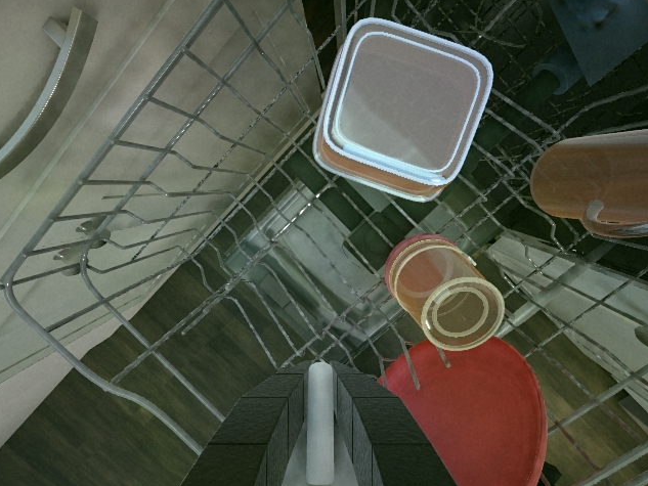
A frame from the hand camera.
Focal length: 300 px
[request] camera to the jar at (x=445, y=298) distance pls
[reply] About 227mm.
[request] camera distance: the surface at (x=498, y=130) less than the food container at (x=391, y=108)? (yes/no)
[reply] No.
[request] how far away is the surface at (x=303, y=50) from the camera in this shot
[reply] Roughly 459mm from the viewpoint.
[request] Distance of the surface at (x=600, y=53) from the lens?
[reply] The surface at (x=600, y=53) sits about 245mm away.
[request] What is the direct line distance between the surface at (x=532, y=485) and the surface at (x=74, y=79)?
[reply] approx 377mm
[request] Which has the lower depth value, the surface at (x=532, y=485) or the surface at (x=71, y=312)?
[reply] Should be the surface at (x=532, y=485).
